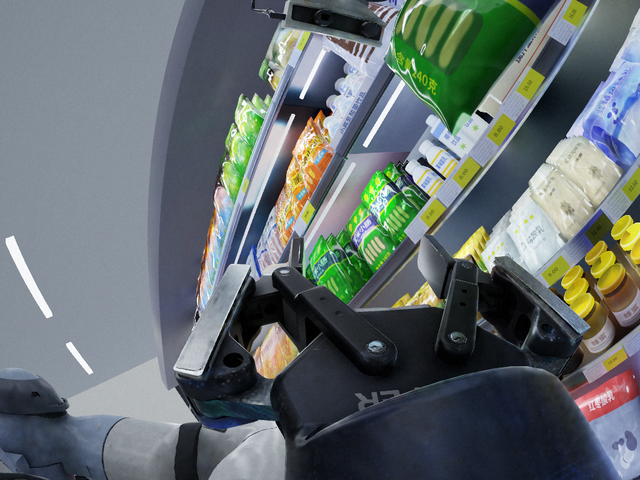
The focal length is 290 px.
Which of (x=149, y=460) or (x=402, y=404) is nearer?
(x=402, y=404)

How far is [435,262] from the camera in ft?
0.47

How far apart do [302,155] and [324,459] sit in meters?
0.70

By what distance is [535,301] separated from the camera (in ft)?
0.30

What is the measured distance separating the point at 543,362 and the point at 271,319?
0.11 m

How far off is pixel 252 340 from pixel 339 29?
1.148ft

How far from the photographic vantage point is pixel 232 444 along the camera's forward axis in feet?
0.80

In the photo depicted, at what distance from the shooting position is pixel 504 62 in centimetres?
11.6

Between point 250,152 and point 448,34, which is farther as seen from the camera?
point 250,152

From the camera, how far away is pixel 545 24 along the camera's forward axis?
256 mm

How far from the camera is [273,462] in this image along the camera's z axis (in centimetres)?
16.1

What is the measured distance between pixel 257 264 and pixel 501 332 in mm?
918

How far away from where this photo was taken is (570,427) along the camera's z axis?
1.04 inches

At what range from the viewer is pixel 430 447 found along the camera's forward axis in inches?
1.21

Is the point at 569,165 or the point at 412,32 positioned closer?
the point at 412,32

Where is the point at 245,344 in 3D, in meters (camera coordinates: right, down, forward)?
(-0.031, 0.043, 0.109)

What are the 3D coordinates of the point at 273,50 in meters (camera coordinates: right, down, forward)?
(-0.130, -0.529, 0.671)

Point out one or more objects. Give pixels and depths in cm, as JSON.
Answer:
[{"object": "green sausage bag", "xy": [329, 271], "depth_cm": 70.7}]
